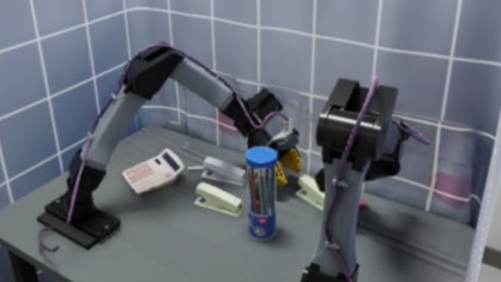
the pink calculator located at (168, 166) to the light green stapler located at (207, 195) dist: 0.2 m
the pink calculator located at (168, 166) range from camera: 1.3 m
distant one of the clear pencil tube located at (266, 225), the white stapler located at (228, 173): the white stapler
